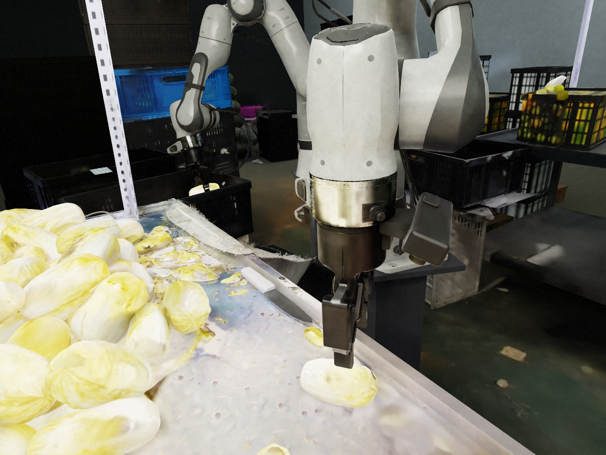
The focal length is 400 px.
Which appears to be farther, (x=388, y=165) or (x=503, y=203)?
(x=503, y=203)

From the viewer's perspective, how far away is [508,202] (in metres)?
1.817

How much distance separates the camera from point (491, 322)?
77.49 inches

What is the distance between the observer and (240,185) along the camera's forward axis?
1.522m

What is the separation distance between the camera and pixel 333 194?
14.71 inches

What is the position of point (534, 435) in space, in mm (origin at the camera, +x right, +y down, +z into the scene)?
(801, 718, 1373)

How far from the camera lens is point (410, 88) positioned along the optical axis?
40.0cm

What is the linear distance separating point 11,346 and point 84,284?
0.559 feet

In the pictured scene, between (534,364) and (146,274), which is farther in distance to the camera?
(534,364)

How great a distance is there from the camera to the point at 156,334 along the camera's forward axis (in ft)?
1.888

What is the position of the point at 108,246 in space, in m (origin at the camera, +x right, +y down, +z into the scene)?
(-0.372, 0.036, 0.758)

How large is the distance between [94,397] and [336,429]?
277 millimetres

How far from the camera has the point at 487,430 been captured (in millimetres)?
442

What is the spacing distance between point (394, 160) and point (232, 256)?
2.033ft

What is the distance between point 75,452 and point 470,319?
1.933 meters

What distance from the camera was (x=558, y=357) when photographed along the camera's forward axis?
1.720m

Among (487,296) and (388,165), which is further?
(487,296)

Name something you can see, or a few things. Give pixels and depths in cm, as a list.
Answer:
- leaf scrap [180,273]: 85.1 cm
- napa cabbage [112,306]: 60.0 cm
- slotted angle post [111,91]: 109.8 cm
- knife [270,289]: 75.9 cm
- woven sack [207,232]: 101.7 cm
